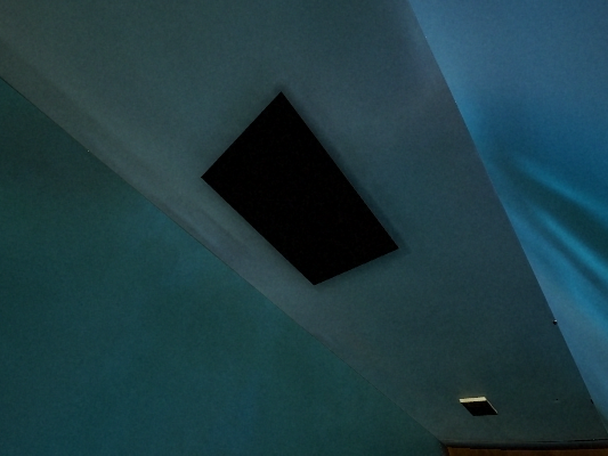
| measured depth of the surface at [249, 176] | 39 cm |
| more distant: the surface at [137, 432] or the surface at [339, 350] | the surface at [339, 350] |
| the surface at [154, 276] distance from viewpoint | 39 cm |
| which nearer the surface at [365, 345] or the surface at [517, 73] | the surface at [517, 73] |
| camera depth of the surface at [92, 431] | 25 cm |
